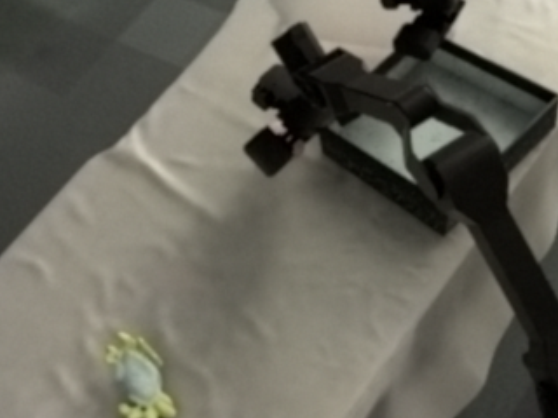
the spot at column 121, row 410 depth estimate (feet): 3.7
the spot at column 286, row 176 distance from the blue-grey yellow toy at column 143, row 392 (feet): 1.4
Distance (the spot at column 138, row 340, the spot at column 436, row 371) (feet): 1.5
